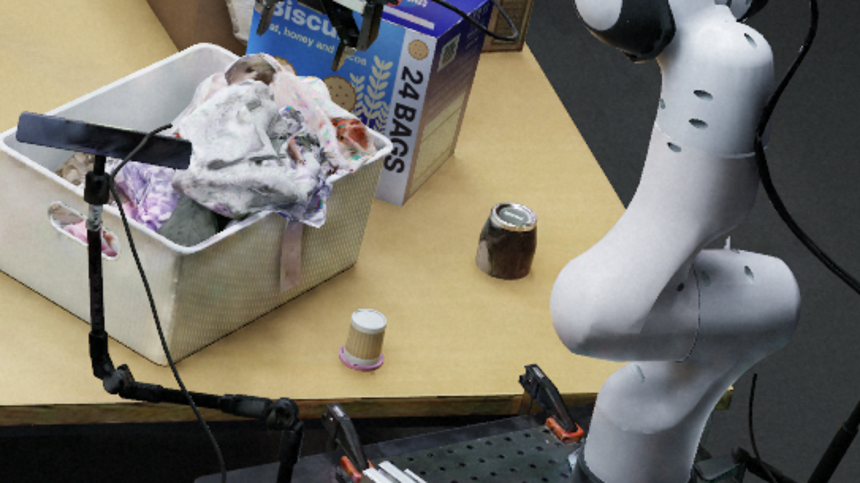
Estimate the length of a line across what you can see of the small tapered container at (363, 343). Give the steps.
Physical size ≈ 6.5 cm
Edge pixels: (359, 365), (370, 308)
Size in pixels = sqrt((370 - 359)^2 + (365 - 308)^2) = 58 px
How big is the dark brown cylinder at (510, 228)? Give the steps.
Physical size ≈ 9.2 cm
Edge pixels: (498, 278), (517, 202)
Size in pixels = sqrt((517 - 498)^2 + (278 - 202)^2) = 78 px
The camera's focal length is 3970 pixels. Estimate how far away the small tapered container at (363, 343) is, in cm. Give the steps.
Depth = focal length * physical size / size in pixels = 3970 * 6.5 / 58 = 444.9 cm
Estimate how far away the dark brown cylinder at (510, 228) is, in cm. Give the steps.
Depth = focal length * physical size / size in pixels = 3970 * 9.2 / 78 = 468.3 cm
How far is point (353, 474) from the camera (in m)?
4.22
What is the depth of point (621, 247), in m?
3.87
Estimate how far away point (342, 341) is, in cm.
448.2
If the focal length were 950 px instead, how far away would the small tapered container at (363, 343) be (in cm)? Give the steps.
Depth = focal length * physical size / size in pixels = 950 * 6.5 / 58 = 106.5 cm
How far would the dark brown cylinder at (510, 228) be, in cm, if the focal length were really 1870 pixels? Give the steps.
Depth = focal length * physical size / size in pixels = 1870 * 9.2 / 78 = 220.6 cm
